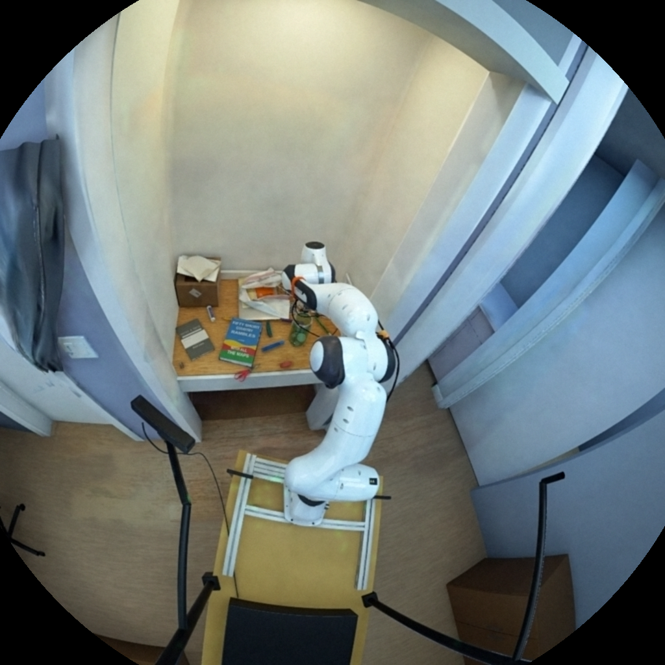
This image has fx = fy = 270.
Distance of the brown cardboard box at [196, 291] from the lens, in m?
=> 1.164 m
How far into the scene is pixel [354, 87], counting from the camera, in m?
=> 0.740 m
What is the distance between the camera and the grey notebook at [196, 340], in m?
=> 1.138 m
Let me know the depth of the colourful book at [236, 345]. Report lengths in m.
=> 1.161 m
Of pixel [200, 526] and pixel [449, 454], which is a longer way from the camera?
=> pixel [449, 454]
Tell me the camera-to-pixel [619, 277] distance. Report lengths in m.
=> 0.817 m
